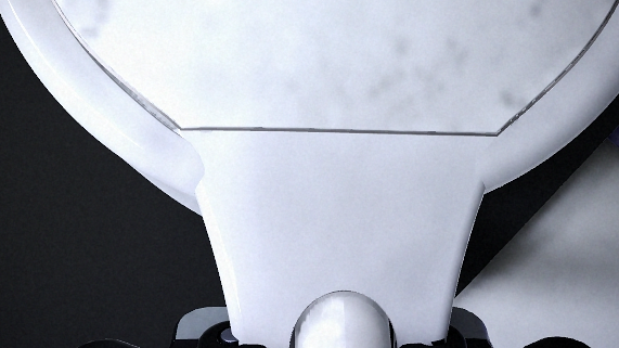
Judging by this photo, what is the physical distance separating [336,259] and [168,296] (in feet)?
0.640

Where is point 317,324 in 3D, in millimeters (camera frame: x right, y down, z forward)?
(1, 24, 131)

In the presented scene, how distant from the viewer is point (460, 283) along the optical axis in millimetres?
318

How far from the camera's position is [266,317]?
0.436 ft

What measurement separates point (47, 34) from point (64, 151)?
193 mm

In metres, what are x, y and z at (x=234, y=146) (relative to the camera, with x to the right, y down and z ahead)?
(-0.012, -0.004, 0.133)

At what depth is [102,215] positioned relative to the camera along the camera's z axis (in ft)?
1.043

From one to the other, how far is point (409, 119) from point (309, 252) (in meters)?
0.026

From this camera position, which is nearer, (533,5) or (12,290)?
(533,5)

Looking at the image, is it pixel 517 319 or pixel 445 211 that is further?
pixel 517 319

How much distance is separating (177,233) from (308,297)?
0.192 metres

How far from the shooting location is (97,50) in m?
0.133

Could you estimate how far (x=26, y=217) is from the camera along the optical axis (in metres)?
0.317

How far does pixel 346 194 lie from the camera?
13.2 cm

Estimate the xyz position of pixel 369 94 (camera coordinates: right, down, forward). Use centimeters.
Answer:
(0.9, -1.3, 13.2)

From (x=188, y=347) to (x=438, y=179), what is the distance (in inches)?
1.99

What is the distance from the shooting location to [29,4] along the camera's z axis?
13.4 cm

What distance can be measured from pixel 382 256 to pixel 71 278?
0.211 m

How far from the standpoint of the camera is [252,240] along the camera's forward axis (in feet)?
0.434

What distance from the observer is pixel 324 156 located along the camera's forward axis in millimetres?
132

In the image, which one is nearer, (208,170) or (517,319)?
(208,170)
